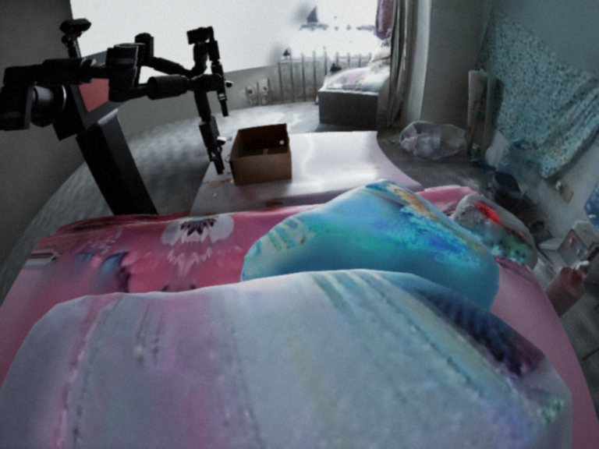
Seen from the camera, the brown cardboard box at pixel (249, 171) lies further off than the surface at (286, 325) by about 669 mm.
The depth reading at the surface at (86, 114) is 654 mm.
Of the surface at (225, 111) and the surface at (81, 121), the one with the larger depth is the surface at (225, 111).
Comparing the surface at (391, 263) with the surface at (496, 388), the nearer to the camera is the surface at (496, 388).
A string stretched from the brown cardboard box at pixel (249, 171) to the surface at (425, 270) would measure 728 mm.
